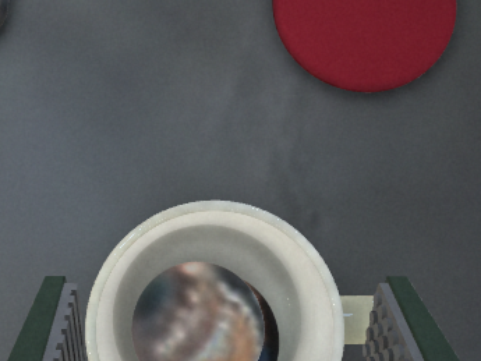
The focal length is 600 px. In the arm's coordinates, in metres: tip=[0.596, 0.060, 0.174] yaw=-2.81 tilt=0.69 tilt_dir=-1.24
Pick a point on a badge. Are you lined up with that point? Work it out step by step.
Badge: at (211, 315)
Spot straight below the gripper: (208, 302)
Gap right in the image ≈ 0.002 m
Gap up in the image ≈ -0.005 m
Image right, in the arm's axes = (cos(yaw), sin(yaw)) = (cos(-2.81), sin(-2.81)) = (-0.946, -0.326)
Image up, in the arm's axes = (-sin(yaw), cos(yaw)) = (0.326, -0.946)
Move = gap right × image right + gap up × image up = 0.002 × (-0.946, -0.326) + (-0.005) × (0.326, -0.946) = (-0.004, 0.004) m
Goal = tip + move = (0.596, 0.060) + (-0.004, 0.004) = (0.592, 0.064) m
Distance to move = √((-0.004)² + 0.004²) = 0.006 m
Lined up (within 0.02 m)? 0.006 < 0.02, so yes
